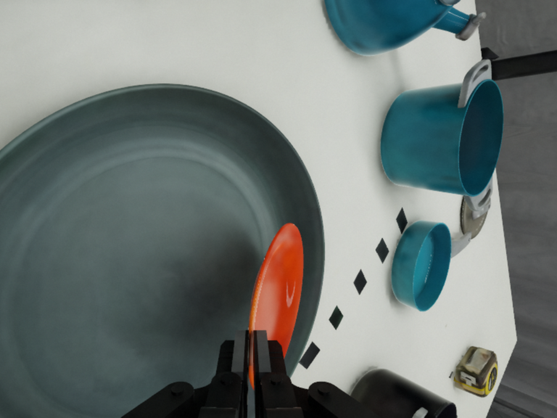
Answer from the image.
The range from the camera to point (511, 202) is 121.5 centimeters.
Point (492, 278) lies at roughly 75.6 centimeters from the camera.
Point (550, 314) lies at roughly 147.9 centimeters from the camera.
